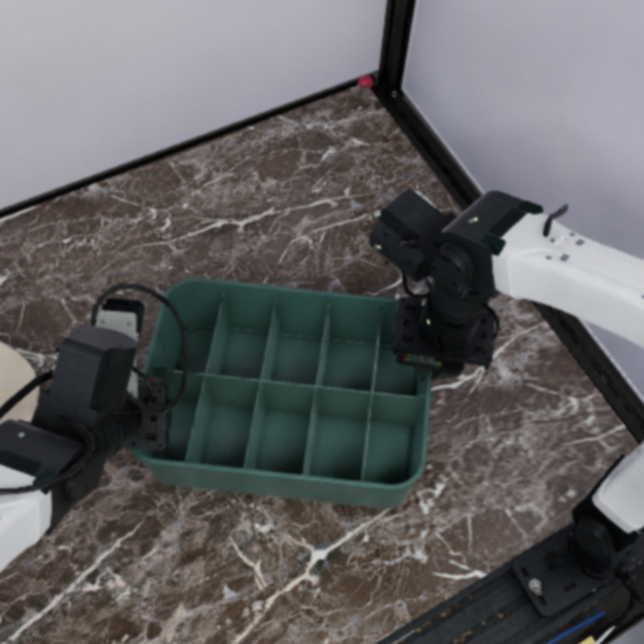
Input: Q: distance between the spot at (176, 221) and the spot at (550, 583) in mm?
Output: 658 millimetres
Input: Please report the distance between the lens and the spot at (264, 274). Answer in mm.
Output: 1160 millimetres
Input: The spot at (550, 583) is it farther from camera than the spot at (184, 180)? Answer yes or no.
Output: No
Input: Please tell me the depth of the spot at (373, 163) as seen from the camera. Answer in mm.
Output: 1265 millimetres
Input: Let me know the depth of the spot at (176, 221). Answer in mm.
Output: 1197 millimetres
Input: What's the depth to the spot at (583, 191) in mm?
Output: 1064 millimetres
